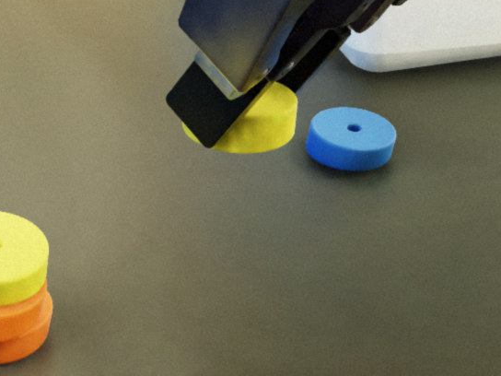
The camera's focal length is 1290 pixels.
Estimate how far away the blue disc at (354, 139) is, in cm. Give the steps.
Physical size ~ 3.5 cm
Edge pixels: (309, 129), (392, 149)
Size in pixels = sqrt((392 - 309)**2 + (149 - 129)**2) = 85 px
Depth = focal length * physical size / size in pixels = 1290 * 3.5 / 85 = 53.1 cm
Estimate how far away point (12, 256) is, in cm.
39.7
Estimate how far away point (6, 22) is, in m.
0.634
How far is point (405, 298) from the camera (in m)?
0.458
